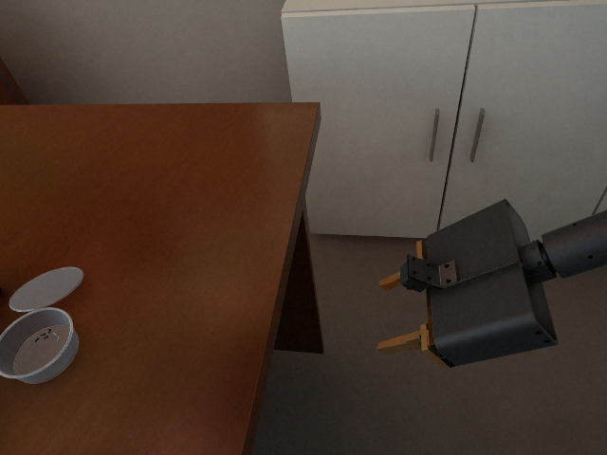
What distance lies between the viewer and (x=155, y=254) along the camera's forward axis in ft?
1.643

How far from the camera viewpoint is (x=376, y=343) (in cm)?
121.4

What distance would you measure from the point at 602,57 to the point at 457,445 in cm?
89.3

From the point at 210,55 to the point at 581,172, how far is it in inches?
47.81

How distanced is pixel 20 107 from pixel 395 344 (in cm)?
73.4

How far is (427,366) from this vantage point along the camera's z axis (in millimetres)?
1156

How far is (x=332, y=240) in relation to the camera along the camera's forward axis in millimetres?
1482

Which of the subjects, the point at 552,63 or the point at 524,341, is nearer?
the point at 524,341

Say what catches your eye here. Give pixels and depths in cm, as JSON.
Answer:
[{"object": "translucent plastic tub", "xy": [22, 348], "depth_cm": 43.0}]

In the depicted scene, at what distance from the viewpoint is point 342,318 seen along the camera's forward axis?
1.278 m

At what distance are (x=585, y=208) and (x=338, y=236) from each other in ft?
2.336

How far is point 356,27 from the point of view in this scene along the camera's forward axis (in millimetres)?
942

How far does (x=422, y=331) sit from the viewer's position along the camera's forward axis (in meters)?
0.413

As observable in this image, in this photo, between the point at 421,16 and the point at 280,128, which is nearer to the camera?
the point at 280,128

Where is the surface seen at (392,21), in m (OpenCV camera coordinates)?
(0.183, -0.426, 0.921)

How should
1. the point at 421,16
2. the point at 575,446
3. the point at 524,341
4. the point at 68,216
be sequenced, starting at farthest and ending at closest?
1. the point at 575,446
2. the point at 421,16
3. the point at 68,216
4. the point at 524,341

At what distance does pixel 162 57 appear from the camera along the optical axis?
159.9 cm

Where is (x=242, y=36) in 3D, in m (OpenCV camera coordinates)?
(-0.205, -0.642, 1.499)
